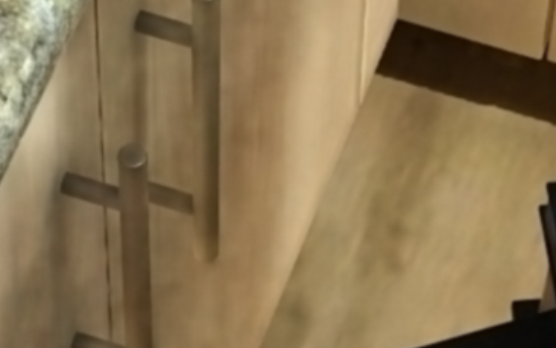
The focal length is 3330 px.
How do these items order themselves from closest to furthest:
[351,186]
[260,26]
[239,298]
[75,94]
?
[75,94]
[260,26]
[239,298]
[351,186]

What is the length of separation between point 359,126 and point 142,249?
31.42 inches

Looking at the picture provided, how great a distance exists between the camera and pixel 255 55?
1.704m

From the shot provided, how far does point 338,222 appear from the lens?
2147 mm

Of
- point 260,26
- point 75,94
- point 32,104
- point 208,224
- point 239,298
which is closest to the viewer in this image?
point 32,104

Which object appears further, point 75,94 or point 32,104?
point 75,94

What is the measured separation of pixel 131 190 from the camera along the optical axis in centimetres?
136.4

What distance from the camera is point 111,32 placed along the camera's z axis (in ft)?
4.568

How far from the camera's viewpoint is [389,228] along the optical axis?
2.145 meters

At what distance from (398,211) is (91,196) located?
0.787 m

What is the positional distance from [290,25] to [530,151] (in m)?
0.444

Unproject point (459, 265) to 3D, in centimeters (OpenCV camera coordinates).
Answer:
(11.6, 5.8, 213.0)

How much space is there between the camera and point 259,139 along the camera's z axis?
70.03 inches

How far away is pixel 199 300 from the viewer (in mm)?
1749

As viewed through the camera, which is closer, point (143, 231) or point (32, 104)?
point (32, 104)

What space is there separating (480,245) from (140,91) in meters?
0.695

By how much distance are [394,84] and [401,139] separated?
4.4 centimetres

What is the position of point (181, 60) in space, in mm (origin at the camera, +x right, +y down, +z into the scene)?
(-45, -53, 1538)

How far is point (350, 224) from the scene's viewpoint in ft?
7.043

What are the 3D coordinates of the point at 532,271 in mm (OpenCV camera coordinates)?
(163, 62, 2129)

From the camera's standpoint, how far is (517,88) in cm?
221.0

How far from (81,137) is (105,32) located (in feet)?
0.152

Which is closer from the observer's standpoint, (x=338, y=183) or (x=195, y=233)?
(x=195, y=233)
